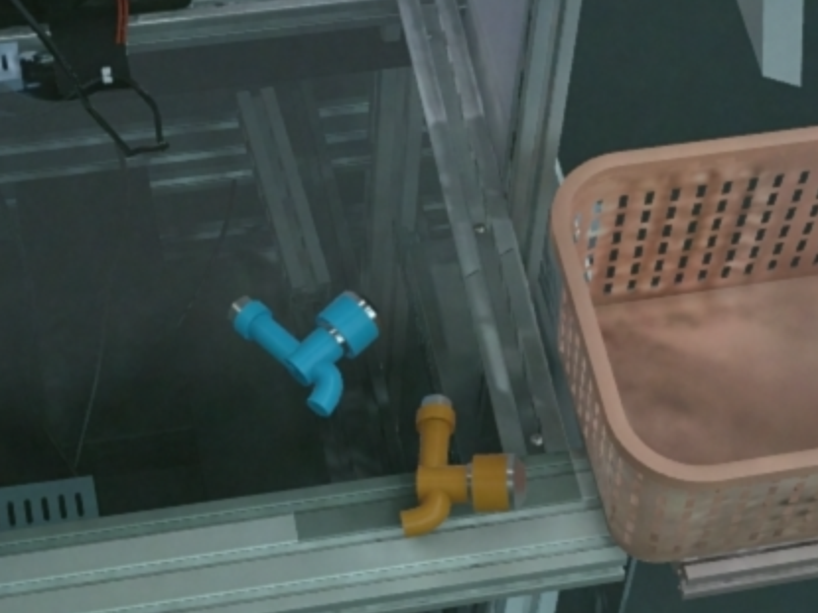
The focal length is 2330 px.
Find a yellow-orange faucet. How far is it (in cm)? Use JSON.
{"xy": [466, 483], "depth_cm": 152.3}
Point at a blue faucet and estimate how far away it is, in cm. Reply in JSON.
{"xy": [357, 312], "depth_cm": 157.8}
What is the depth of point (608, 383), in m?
1.425
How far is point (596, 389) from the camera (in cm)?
143.1
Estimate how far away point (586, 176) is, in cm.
151.5
